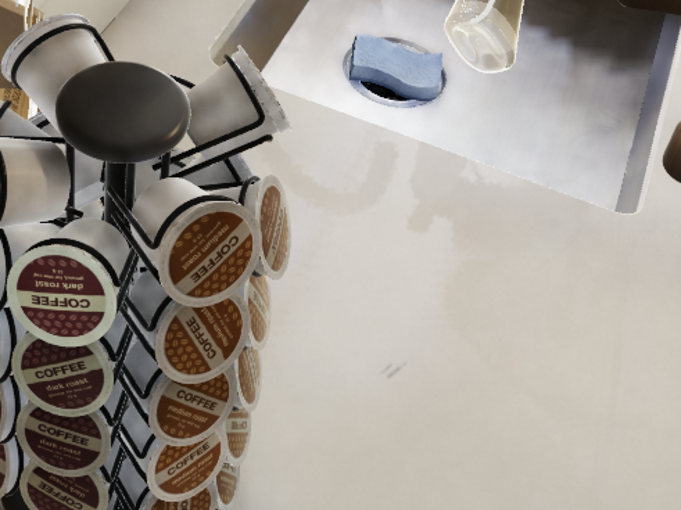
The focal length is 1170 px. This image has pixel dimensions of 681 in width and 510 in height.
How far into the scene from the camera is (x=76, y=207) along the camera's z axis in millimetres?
626

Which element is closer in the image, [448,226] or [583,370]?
[583,370]

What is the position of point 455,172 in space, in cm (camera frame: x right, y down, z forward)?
(10.1, -7.2, 102.3)

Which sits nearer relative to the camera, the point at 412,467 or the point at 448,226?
the point at 412,467

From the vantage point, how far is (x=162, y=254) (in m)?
0.491

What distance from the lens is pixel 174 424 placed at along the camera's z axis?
0.592 metres

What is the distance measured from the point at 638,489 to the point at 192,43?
1.811ft

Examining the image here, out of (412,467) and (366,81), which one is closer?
(412,467)

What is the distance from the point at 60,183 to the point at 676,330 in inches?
23.08

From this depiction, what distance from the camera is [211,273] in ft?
1.671

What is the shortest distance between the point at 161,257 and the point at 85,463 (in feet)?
0.552

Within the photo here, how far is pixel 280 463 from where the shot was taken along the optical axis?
813mm

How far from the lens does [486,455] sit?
844 mm

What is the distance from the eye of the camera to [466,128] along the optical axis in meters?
1.320

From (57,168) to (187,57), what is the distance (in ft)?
1.835

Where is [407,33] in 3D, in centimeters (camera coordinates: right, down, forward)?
(8.1, -27.0, 141.4)

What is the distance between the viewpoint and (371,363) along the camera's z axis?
0.878m
